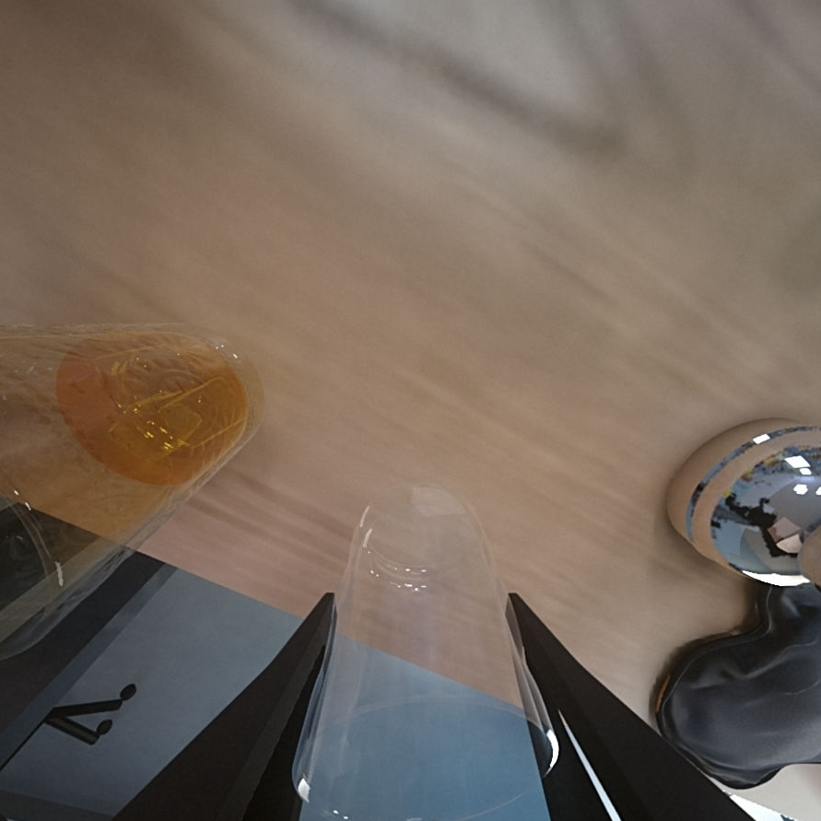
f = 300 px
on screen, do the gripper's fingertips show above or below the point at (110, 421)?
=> below
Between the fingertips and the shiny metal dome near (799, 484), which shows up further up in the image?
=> the shiny metal dome near (799, 484)
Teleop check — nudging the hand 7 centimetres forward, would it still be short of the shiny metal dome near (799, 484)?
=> no
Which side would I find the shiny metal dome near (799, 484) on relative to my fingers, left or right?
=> right
